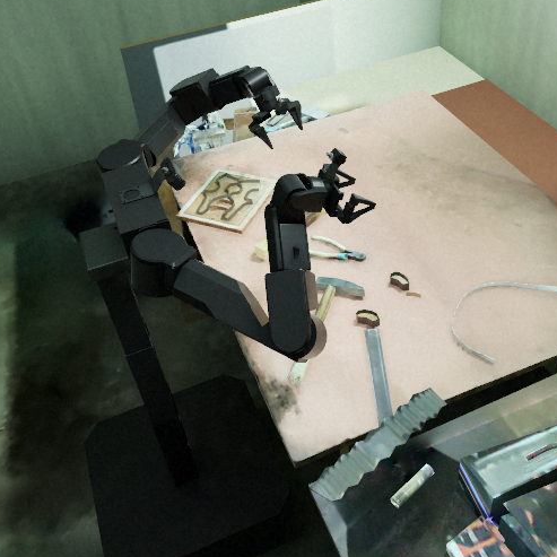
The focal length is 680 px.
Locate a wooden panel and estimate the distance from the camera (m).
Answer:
(209, 198), 2.000 m

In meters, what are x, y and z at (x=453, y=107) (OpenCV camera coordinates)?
(0.622, -0.607, 2.328)

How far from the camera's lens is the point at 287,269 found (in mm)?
1405

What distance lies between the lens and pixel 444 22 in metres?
2.584

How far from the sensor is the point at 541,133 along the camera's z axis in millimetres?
2162

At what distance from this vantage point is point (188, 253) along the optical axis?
1491 millimetres

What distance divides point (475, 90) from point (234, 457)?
1.557 metres

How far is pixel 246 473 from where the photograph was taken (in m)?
2.355

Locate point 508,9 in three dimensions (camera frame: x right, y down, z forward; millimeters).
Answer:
(780, -910, 2179)

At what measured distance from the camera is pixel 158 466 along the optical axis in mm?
2417

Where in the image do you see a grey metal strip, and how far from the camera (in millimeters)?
[380,390], 1469 millimeters

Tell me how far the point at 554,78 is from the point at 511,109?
216mm

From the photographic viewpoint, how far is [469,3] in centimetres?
238.2

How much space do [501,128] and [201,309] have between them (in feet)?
4.291

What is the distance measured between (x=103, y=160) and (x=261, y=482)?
1.197 m

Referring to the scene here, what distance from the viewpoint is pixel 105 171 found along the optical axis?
1.749 metres
